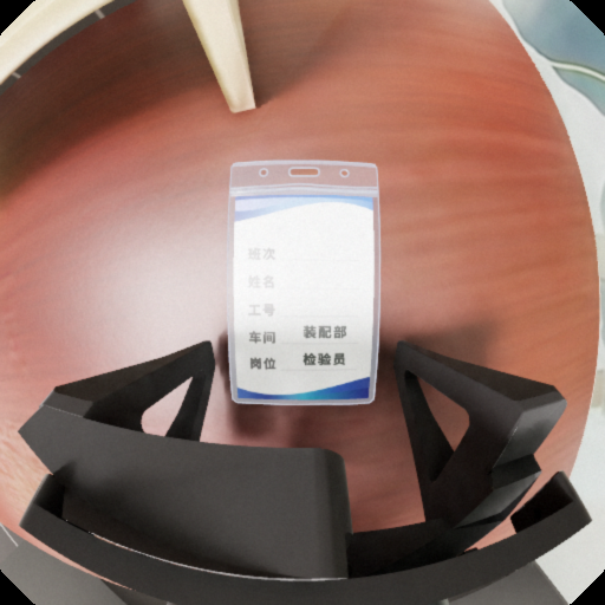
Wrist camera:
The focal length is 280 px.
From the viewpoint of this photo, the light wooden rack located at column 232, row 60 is 8.0 centimeters away.
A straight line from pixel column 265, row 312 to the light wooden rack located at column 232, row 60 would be 11.2 centimeters long.
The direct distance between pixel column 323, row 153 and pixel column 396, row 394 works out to 12.5 centimeters.
